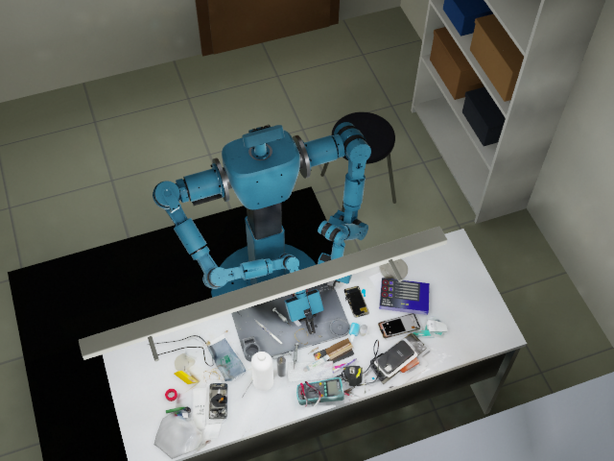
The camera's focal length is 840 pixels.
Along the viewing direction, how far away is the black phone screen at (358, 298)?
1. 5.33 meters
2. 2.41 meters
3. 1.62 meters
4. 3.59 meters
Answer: 4
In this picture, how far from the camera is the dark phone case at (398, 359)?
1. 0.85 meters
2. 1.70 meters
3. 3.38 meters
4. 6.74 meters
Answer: 3
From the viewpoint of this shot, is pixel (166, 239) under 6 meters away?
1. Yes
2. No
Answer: 1
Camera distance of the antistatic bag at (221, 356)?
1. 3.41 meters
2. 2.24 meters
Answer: 1
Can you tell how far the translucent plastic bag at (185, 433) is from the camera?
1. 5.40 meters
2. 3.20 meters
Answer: 2
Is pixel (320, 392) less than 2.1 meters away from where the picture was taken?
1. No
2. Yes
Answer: 1
